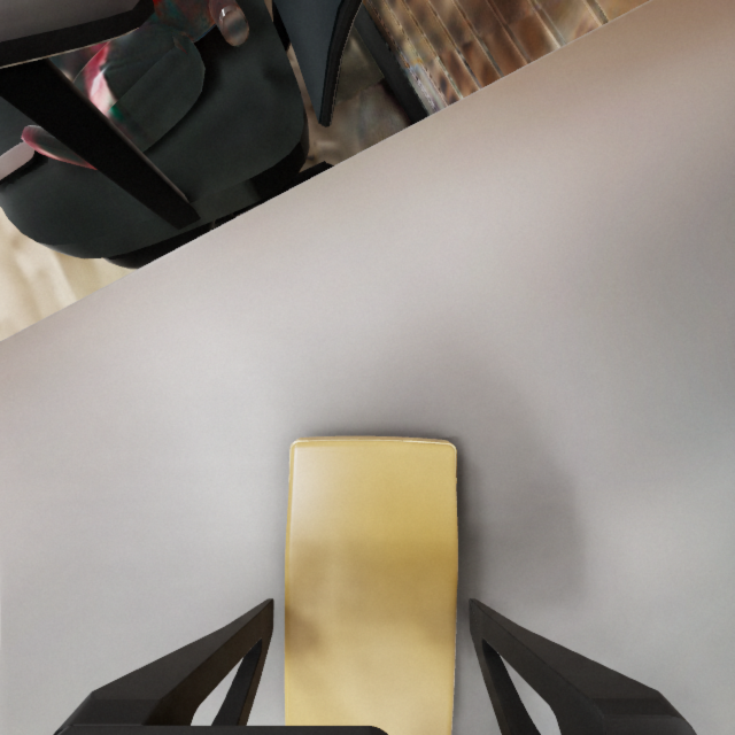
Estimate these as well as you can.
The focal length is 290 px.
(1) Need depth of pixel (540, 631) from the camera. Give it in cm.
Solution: 14.7
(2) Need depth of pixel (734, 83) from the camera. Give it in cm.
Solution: 16.5
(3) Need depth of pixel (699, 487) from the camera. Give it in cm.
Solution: 15.2
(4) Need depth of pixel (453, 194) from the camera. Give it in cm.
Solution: 16.0
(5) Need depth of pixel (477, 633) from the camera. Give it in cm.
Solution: 12.2
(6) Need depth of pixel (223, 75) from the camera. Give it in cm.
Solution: 46.1
